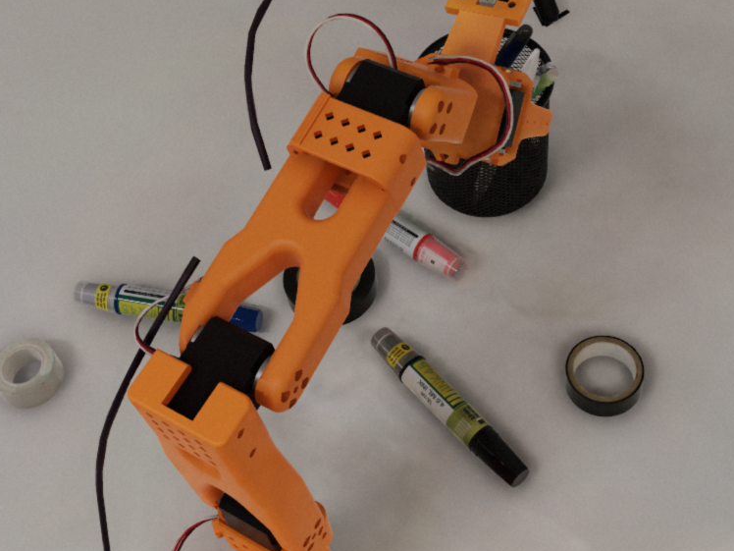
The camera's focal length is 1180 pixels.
Is the tape @ x=603, y=347 small enough across to fit a 0.02 m opening? (yes/no)
Answer: no
What's the straight distance from the red marker @ x=404, y=240 over to the tape @ x=603, y=347? [metres]
Answer: roughly 0.150 m
